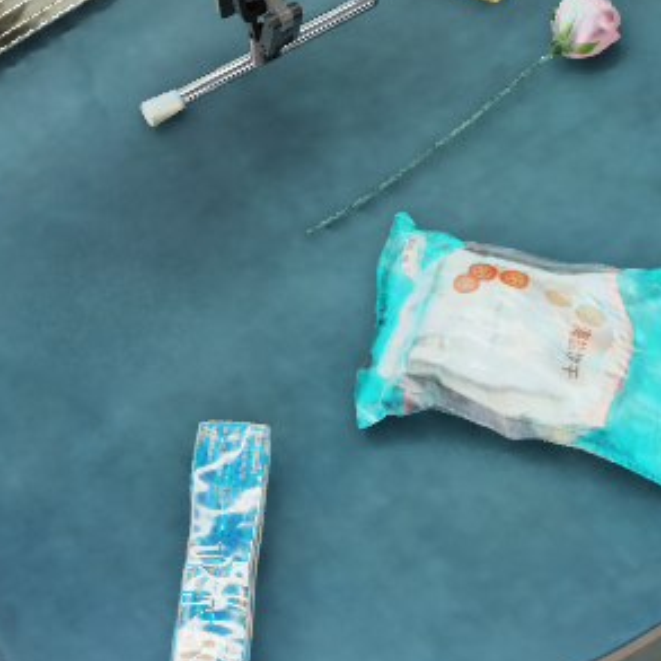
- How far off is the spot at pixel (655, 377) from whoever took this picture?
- Approx. 3.11 m
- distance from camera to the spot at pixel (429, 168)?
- Approx. 3.25 m
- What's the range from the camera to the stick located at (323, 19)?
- Approx. 3.30 m
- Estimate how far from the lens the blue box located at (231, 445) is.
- Approx. 3.08 m
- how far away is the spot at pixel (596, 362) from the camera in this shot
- Approx. 3.11 m
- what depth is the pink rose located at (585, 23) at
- Approx. 3.25 m
